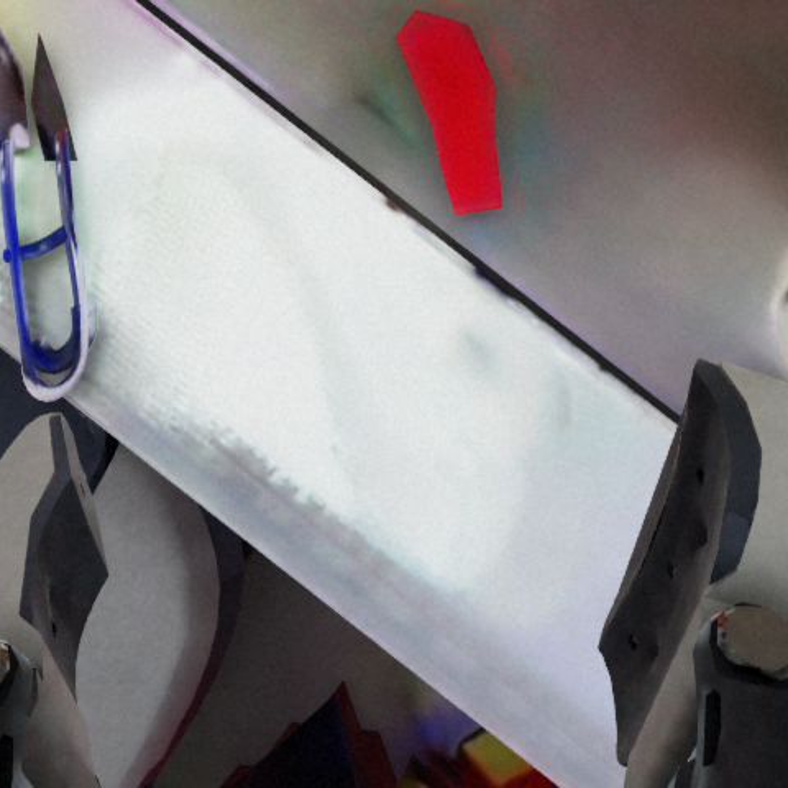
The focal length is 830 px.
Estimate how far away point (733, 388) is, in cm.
9.2
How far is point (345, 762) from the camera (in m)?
0.672
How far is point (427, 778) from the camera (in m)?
0.853
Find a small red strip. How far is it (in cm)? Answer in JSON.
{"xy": [453, 56], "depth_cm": 27.0}
